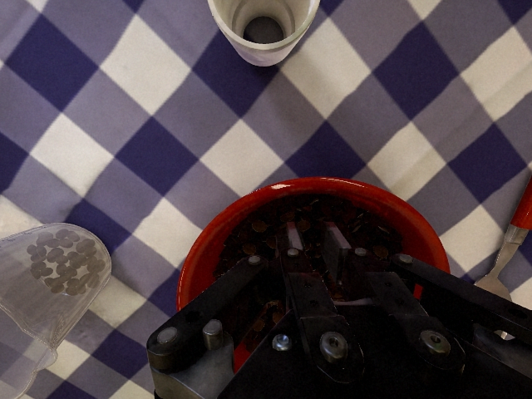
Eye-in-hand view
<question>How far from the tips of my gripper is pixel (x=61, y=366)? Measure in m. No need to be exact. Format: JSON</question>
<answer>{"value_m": 0.26}</answer>
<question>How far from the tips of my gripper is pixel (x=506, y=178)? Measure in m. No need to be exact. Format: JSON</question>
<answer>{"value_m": 0.16}</answer>
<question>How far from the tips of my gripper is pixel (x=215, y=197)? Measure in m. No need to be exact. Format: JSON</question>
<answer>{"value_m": 0.07}</answer>
